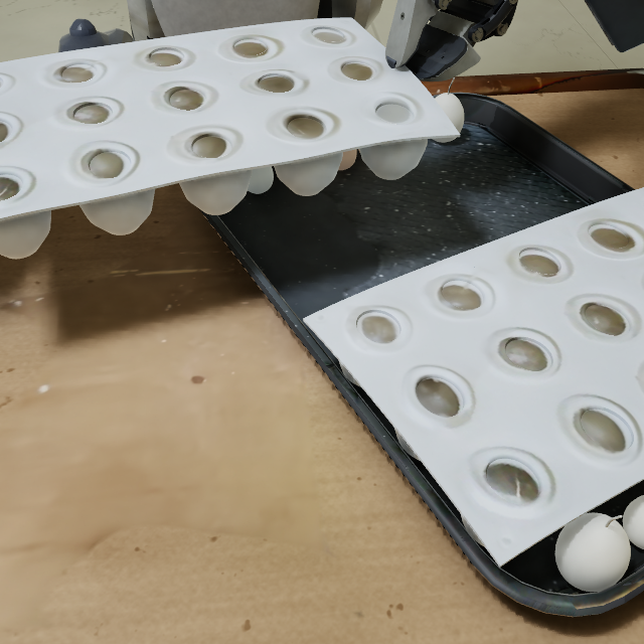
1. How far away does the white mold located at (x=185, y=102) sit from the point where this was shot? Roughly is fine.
The white mold located at (x=185, y=102) sits about 0.46 metres away.
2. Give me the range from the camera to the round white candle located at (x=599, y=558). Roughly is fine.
Somewhere near 0.32 metres.
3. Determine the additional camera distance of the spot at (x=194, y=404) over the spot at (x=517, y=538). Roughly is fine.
0.11 metres, approximately.
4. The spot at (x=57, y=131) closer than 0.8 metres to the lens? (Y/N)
Y
